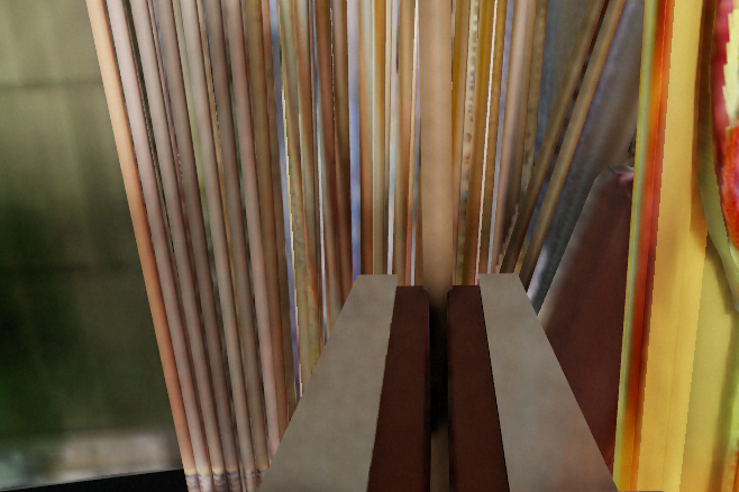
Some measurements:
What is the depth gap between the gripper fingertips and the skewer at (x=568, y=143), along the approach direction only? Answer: The approach-axis offset between the TCP and the skewer at (x=568, y=143) is 10.7 cm.
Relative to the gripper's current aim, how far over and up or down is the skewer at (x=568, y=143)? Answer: In the plane at right angles to the fingers, the tool must move to align with the skewer at (x=568, y=143) by 2.8 cm to the right and 0.4 cm up.
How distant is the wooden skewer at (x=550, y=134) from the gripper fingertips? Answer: The separation between the fingertips and the wooden skewer at (x=550, y=134) measures 10.9 cm.
